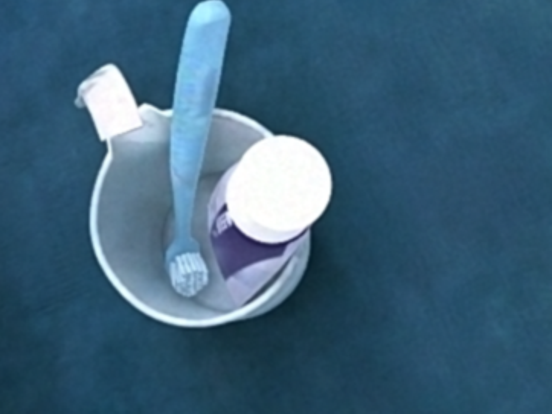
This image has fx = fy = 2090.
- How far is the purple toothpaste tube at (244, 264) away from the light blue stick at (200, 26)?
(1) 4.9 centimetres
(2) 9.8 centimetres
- 2
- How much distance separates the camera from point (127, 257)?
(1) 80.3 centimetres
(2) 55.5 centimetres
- 1
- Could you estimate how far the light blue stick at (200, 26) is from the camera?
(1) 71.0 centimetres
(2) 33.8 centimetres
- 1
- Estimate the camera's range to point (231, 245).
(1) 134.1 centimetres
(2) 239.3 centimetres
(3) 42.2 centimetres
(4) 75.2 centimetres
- 4
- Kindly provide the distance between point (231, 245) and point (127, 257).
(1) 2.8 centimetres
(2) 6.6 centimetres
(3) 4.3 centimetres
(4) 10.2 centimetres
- 2
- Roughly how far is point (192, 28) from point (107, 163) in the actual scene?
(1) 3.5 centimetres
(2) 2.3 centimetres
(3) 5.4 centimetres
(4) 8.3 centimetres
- 4
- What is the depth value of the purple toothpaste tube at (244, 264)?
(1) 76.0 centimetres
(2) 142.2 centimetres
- 1
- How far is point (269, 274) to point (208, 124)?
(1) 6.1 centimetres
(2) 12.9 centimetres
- 1
